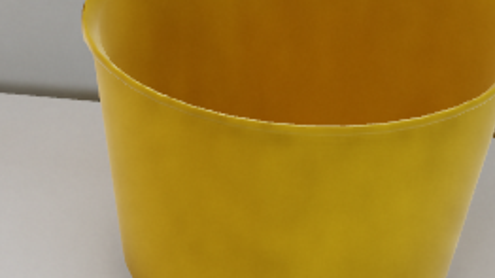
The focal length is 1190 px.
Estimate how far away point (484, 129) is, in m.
0.357
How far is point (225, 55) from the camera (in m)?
0.459
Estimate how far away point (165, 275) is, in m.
0.388
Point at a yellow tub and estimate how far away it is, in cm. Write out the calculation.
Position in the image: (259, 152)
Opposite edges: (106, 140), (491, 140)
Size in pixels = 491 − 106 = 385 px
True size ≈ 11.7 cm
Depth = focal length × true size ÷ size in pixels = 1190 × 11.7 ÷ 385 = 36.2 cm
